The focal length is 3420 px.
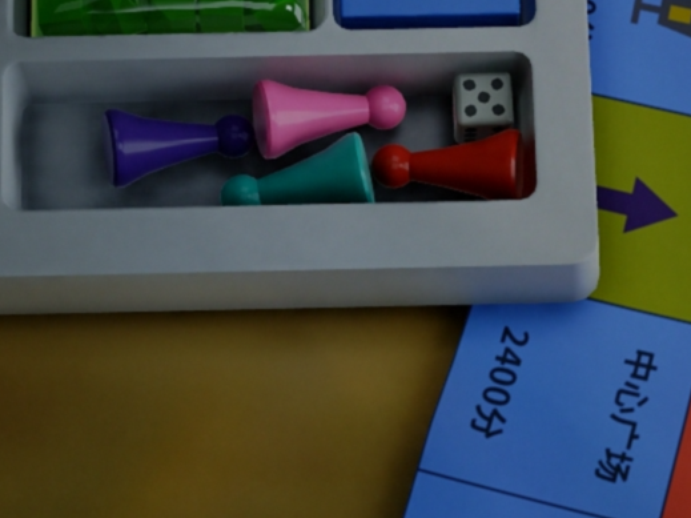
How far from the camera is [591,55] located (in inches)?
23.91

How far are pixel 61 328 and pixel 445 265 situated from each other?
68 millimetres

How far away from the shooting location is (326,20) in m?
0.591

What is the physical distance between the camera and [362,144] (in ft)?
1.948

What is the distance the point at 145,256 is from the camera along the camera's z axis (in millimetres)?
577

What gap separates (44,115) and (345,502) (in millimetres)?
88

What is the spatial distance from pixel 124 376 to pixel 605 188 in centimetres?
9.0

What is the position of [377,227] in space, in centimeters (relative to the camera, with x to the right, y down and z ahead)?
(0.5, -0.5, 57.8)

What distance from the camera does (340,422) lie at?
586mm

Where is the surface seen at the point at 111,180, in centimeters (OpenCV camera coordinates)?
(-4.1, -1.4, 59.1)

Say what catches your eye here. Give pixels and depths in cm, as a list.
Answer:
- purple pawn (132, 147): 58.6 cm
- pink pawn (309, 111): 59.0 cm
- red pawn (490, 179): 58.5 cm

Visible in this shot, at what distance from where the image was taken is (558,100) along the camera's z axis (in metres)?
0.586

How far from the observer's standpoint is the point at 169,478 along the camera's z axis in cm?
58.3

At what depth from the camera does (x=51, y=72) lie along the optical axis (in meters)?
0.593

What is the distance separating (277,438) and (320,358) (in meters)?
0.016
